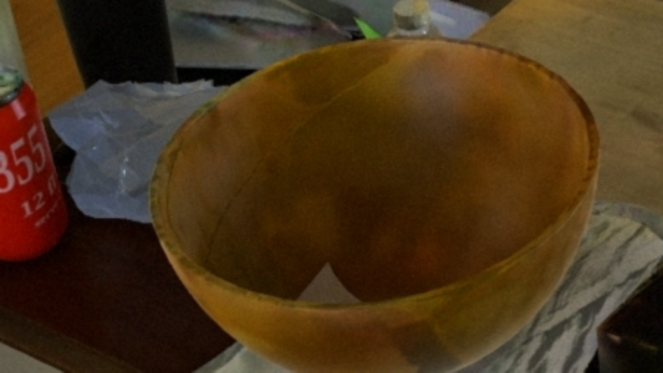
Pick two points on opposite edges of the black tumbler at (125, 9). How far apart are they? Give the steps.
Actual span ≈ 7.5 cm
Opposite edges: (63, 24), (164, 1)
Span in pixels = √((164 - 63)² + (24 - 1)²) = 104 px
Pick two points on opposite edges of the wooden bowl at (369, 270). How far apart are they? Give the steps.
Actual span ≈ 27.5 cm
Opposite edges: (149, 204), (591, 204)
Span in pixels = 591 - 149 = 442 px
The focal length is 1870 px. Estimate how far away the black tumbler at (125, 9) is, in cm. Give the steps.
Distance from the camera = focal length · actual span / span in pixels = 1870 · 7.5 / 104 = 134.9 cm
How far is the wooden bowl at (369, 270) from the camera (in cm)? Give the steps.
Distance from the camera = focal length · actual span / span in pixels = 1870 · 27.5 / 442 = 116.3 cm
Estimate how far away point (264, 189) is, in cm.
126.0
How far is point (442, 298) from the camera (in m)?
1.047
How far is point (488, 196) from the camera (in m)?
1.265
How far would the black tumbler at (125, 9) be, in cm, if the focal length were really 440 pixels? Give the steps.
Distance from the camera = focal length · actual span / span in pixels = 440 · 7.5 / 104 = 31.7 cm
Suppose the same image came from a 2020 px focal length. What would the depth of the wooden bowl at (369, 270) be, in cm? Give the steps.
Distance from the camera = focal length · actual span / span in pixels = 2020 · 27.5 / 442 = 125.7 cm
